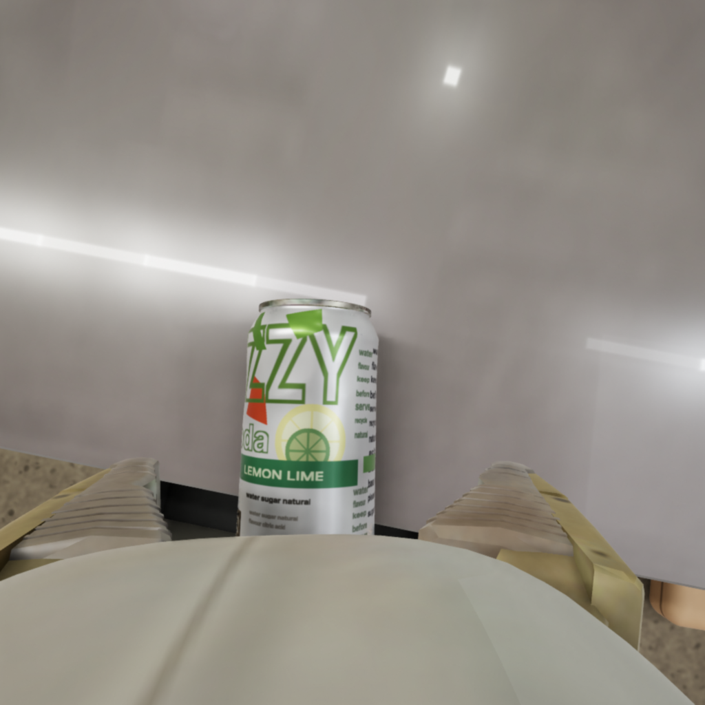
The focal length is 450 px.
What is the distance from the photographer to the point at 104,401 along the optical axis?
0.249 meters

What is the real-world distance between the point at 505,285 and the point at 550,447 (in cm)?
9.3

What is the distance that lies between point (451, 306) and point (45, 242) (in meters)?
0.238

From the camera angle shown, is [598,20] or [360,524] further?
[598,20]

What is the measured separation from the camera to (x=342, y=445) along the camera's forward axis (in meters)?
0.188

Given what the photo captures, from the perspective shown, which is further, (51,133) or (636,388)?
(51,133)

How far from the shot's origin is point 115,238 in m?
0.260

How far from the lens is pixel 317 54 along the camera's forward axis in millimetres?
272

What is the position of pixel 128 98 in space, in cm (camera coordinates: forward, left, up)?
(27.0, 13.5, 15.3)

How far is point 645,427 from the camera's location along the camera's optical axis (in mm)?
245

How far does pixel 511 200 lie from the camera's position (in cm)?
26.0

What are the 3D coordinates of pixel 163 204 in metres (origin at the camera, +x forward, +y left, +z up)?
(0.262, 0.111, 0.087)

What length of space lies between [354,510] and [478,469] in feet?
0.283

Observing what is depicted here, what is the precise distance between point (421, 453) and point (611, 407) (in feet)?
0.355

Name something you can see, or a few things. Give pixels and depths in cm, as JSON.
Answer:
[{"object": "lemon lime soda can", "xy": [281, 456], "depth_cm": 18.4}]

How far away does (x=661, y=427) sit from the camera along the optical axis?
24.5 cm

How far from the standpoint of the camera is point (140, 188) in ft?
0.863

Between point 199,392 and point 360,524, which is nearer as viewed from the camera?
point 360,524
